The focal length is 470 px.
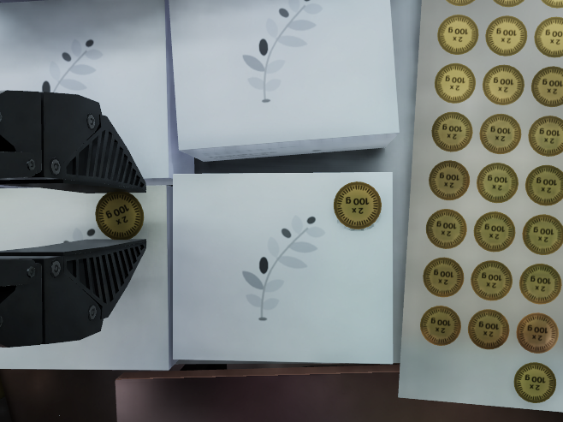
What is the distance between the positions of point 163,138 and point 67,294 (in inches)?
3.89

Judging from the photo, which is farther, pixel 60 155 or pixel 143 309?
pixel 143 309

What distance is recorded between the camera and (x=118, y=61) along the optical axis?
223 millimetres

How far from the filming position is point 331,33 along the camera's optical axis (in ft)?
0.70

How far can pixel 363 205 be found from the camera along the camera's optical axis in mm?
212

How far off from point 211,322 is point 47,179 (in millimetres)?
105

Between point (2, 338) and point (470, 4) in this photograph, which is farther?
point (470, 4)

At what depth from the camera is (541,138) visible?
9.74 inches

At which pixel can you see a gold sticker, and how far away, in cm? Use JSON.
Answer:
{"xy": [122, 222], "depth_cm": 20.0}

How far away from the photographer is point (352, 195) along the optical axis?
21.2cm

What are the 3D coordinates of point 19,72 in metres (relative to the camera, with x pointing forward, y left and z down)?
(0.226, 0.126, -0.067)

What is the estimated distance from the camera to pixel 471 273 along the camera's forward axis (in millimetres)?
251

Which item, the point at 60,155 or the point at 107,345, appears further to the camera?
the point at 107,345

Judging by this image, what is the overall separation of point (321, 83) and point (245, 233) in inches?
3.03

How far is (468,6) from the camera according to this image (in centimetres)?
25.1

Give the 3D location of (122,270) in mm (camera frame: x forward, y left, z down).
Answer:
(181, 61, 23)

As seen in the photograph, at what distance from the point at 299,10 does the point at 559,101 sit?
146 millimetres

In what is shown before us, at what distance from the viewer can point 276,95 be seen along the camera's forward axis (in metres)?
0.22
